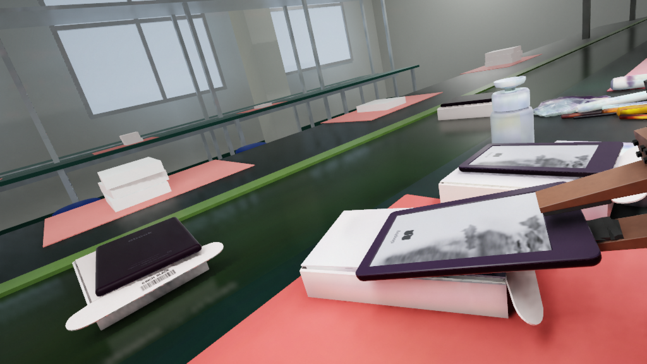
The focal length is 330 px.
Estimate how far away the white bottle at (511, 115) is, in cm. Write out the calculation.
Actual span ≈ 10.1 cm
Endpoints: (510, 77), (512, 142)
Span in pixels = √((512 - 510)² + (142 - 77)²) = 65 px
Depth = focal length × actual span / span in pixels = 330 × 10.1 / 65 = 51.3 cm
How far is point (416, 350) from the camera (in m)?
0.239
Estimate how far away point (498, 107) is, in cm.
49.9
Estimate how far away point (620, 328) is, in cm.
22.0
